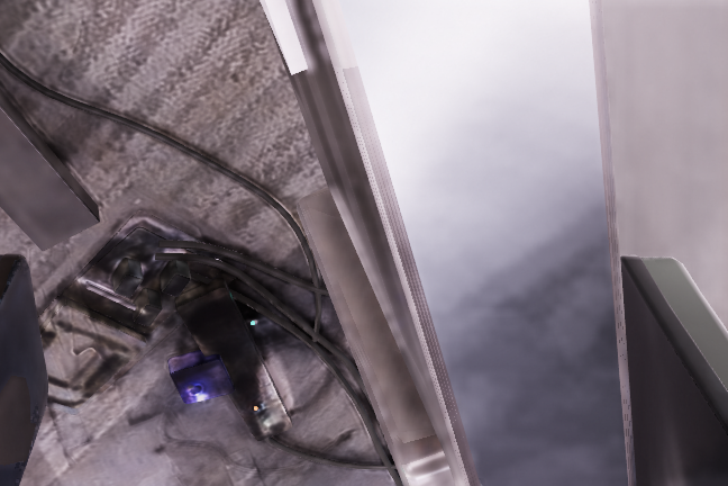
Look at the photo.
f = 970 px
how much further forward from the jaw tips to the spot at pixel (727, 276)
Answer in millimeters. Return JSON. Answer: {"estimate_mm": 66}
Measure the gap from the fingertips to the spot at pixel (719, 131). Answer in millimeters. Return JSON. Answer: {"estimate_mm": 91}
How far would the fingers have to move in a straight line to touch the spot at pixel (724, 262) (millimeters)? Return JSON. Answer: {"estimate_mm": 113}
